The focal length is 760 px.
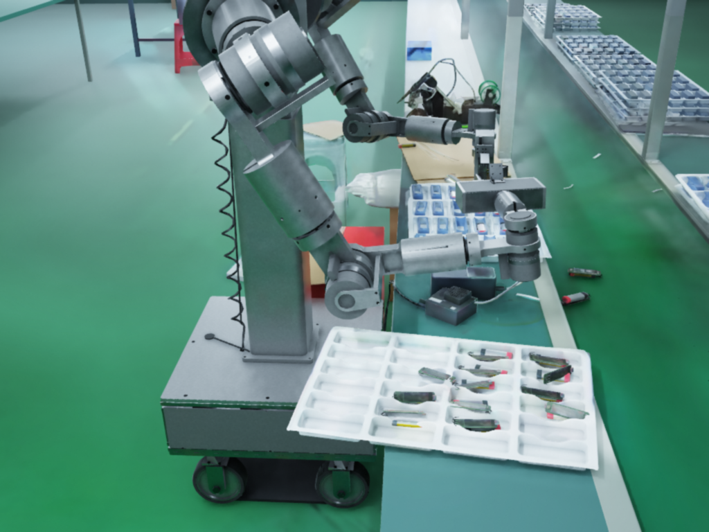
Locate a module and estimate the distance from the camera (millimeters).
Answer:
[559, 376], 1274 millimeters

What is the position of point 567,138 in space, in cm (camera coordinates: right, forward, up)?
(72.5, 257.7, 43.3)

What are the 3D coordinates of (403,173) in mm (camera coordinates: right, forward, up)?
(143, 2223, 272)

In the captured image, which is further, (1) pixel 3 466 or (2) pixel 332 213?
(1) pixel 3 466

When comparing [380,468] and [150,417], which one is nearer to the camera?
[380,468]

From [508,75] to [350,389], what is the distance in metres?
1.288

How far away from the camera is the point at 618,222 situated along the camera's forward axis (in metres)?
1.946

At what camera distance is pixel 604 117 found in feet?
9.016

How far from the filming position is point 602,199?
6.845 ft

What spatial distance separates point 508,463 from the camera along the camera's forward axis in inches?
43.69

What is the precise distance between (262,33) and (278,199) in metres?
0.262

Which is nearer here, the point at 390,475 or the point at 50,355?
the point at 390,475

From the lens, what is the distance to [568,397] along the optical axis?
1244mm

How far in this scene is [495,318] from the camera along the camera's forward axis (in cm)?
147.8

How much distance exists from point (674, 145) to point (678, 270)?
87.0 cm

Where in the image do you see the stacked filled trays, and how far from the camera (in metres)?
[629, 86], 2.821 metres

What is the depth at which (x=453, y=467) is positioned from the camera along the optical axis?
110.4 cm

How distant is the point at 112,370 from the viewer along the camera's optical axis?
265.4cm

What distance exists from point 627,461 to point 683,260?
758 mm
